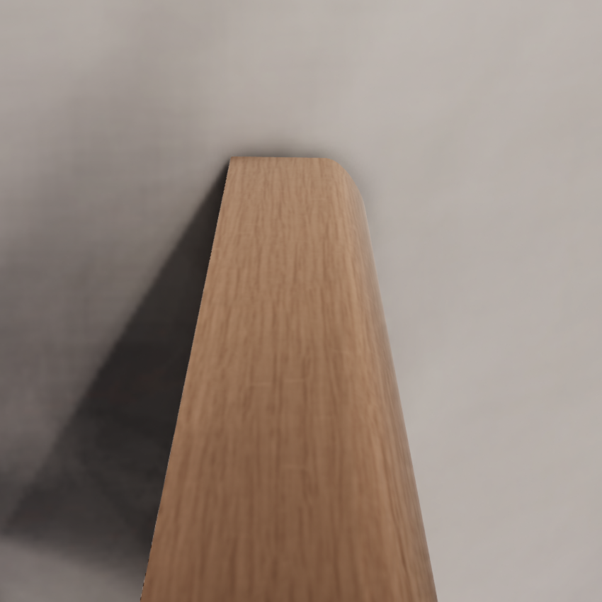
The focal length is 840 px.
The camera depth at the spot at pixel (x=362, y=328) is 4.7 inches.
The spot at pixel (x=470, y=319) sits 8.7 inches from the camera.
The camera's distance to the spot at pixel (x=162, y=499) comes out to 3.4 inches.
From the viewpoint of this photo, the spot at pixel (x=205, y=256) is 7.3 inches away.
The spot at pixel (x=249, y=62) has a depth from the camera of 6.6 inches.
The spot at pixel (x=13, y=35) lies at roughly 5.9 inches from the camera.
